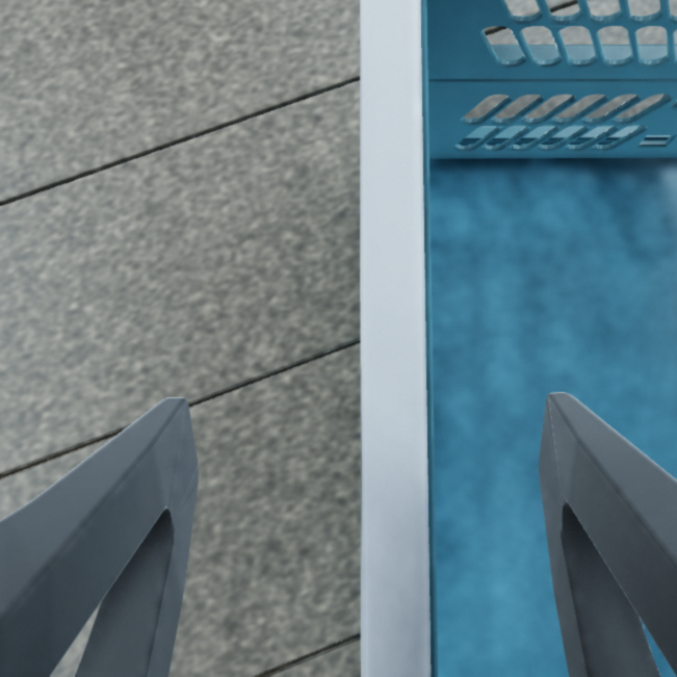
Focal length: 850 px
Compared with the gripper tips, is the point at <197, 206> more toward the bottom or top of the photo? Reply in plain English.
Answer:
The point at <197, 206> is nearer the top of the photo than the gripper tips.
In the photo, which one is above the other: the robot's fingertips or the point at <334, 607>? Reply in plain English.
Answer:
In the photo, the robot's fingertips are above the point at <334, 607>.
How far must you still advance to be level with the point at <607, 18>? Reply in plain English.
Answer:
4.1 in ahead.
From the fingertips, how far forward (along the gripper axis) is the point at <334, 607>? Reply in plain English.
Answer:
The point at <334, 607> is 3.2 in ahead.
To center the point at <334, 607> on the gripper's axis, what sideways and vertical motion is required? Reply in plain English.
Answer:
Shift 0.5 in to the left and 5.7 in down.
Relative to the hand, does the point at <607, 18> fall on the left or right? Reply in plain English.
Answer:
Right!
